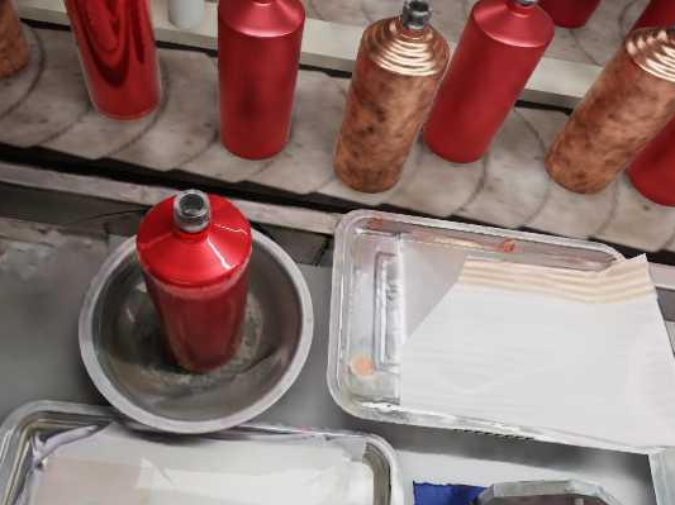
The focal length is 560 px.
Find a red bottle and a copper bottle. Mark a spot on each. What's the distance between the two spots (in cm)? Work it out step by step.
Red bottle: pixel (115, 51), depth ≈ 55.7 cm
Copper bottle: pixel (630, 90), depth ≈ 52.5 cm
Gap across the image ≈ 49.1 cm
Depth gap = 55.7 - 52.5 = 3.2 cm
Total distance = sqrt(gap across the image^2 + depth gap^2) = sqrt(49.1^2 + 3.2^2) = 49.2 cm
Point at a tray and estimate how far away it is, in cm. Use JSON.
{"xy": [369, 246], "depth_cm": 56.8}
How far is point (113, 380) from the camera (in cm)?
48.1
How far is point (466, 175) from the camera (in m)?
0.64
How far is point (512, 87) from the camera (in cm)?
55.2
